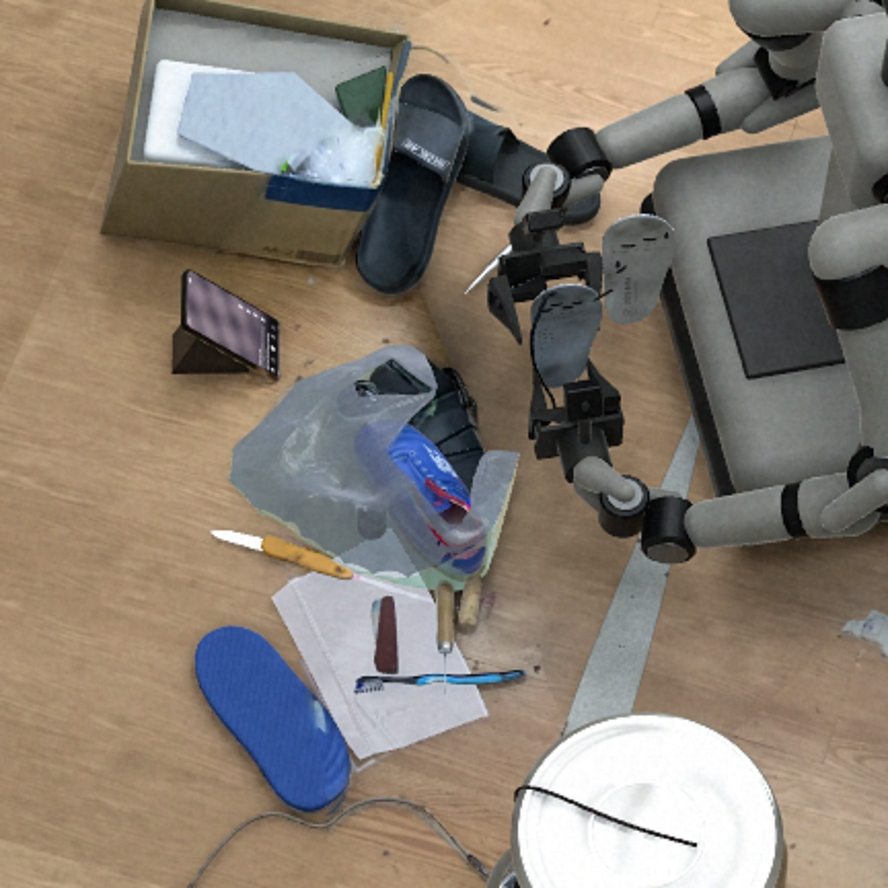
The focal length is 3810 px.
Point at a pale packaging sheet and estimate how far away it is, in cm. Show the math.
Pixel: (208, 101)
Edge pixels: (150, 114), (384, 131)
Size in pixels = sqrt((384 - 150)**2 + (131 - 114)**2) = 235 px
Actual size ~ 28.1 cm
Distance from the camera = focal length * actual size / size in pixels = 3810 * 28.1 / 235 = 455.6 cm
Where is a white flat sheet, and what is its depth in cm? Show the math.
Pixel: (334, 632)
Edge pixels: (316, 683), (437, 623)
Size in pixels = sqrt((437 - 316)**2 + (683 - 623)**2) = 135 px
Actual size ~ 16.1 cm
Distance from the camera = focal length * actual size / size in pixels = 3810 * 16.1 / 135 = 454.4 cm
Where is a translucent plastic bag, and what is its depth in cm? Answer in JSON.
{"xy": [336, 465], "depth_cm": 452.3}
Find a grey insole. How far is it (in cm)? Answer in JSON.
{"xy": [632, 247], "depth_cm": 423.7}
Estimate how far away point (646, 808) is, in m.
3.881
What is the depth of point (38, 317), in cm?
465.1
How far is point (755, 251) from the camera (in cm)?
452.9
